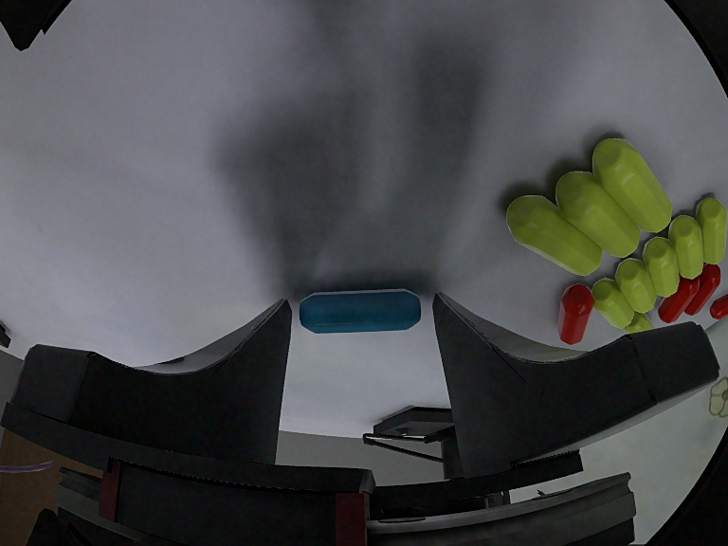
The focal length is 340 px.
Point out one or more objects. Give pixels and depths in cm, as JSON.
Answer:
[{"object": "red stick", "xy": [573, 304], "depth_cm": 14.2}, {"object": "blue stick", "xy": [334, 315], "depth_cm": 13.8}, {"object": "yellow-green stick", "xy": [639, 191], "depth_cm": 8.0}]

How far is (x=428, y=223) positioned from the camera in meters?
0.12

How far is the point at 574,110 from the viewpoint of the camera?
0.08 metres

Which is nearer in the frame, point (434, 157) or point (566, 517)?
point (566, 517)

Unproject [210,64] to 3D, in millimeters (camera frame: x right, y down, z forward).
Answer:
(-39, -53, 69)

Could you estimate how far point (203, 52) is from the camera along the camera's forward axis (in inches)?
2.58

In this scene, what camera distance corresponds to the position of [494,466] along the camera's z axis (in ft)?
0.26

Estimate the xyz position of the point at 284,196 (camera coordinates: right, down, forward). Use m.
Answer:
(-0.026, -0.025, 0.106)

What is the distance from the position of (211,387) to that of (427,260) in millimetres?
92

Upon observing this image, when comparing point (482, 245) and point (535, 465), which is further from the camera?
point (482, 245)

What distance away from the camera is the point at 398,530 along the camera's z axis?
2.9 centimetres

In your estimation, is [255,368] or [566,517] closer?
[566,517]

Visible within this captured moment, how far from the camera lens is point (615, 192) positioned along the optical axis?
8.5cm

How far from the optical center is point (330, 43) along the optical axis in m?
0.07

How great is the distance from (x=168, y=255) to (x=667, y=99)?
19.8 centimetres

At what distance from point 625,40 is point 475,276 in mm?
110

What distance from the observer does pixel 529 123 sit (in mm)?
84

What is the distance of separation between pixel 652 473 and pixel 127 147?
53.4 cm
